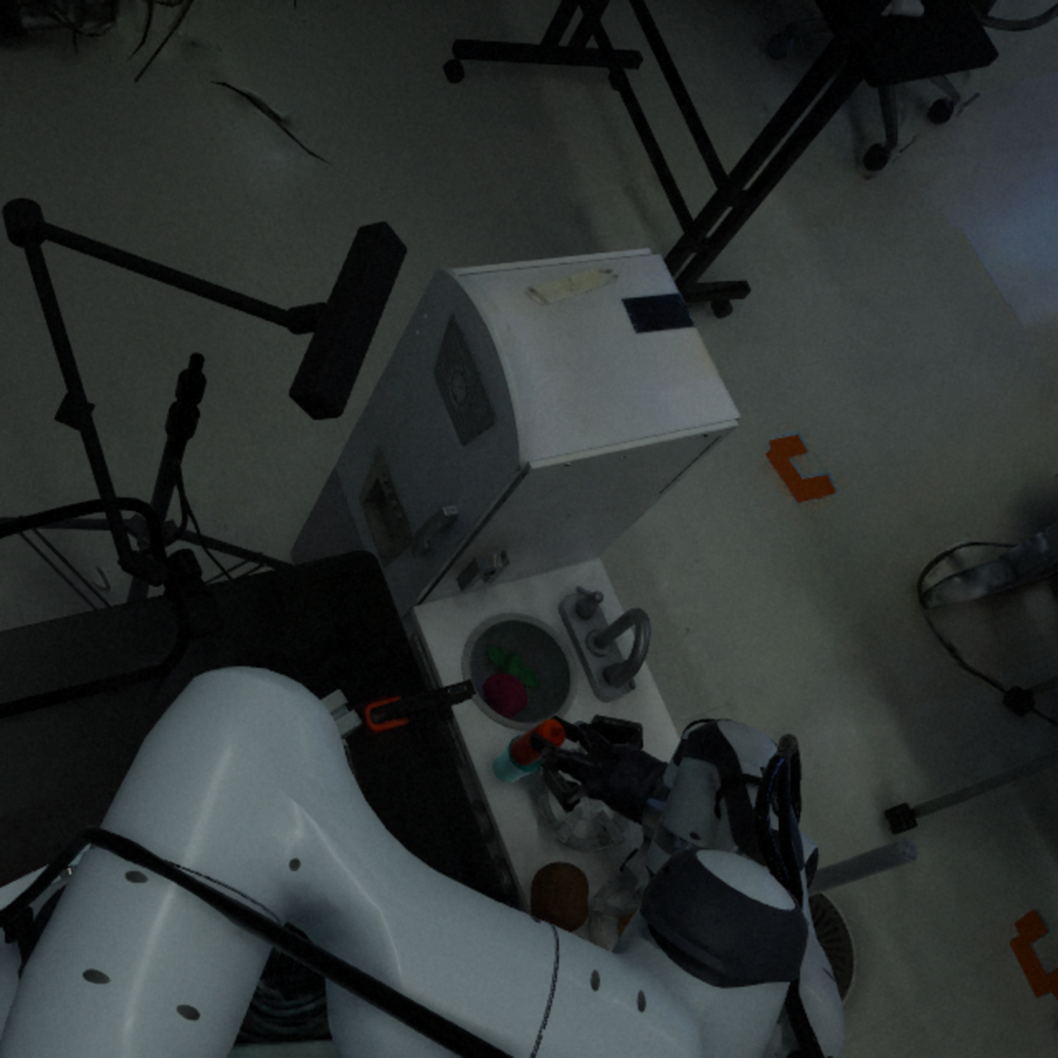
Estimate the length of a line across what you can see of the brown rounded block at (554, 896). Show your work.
True span ≈ 7.2 cm
Opposite edges: (531, 896), (588, 896)
Apparent span = 588 - 531 = 57 px
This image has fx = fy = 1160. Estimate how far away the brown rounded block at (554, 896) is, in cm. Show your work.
Distance from the camera = focal length * true span / apparent span = 1160 * 7.2 / 57 = 146.5 cm
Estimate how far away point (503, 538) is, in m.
1.399
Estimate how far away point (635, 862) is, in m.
1.262
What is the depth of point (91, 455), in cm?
100.5
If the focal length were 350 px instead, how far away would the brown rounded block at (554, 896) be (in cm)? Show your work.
Distance from the camera = focal length * true span / apparent span = 350 * 7.2 / 57 = 44.2 cm
